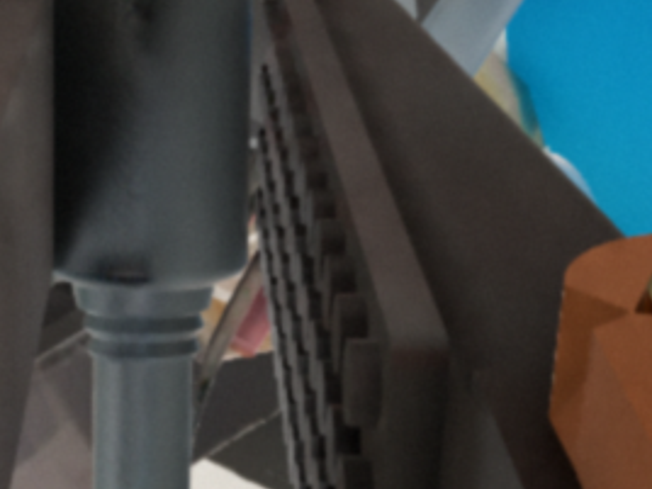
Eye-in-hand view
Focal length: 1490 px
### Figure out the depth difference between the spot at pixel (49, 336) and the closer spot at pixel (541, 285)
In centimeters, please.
33.2

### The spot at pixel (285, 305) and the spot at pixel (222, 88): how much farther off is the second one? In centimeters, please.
2.3

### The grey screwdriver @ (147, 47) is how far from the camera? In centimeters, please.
10.2

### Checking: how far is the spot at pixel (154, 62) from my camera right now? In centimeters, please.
10.2

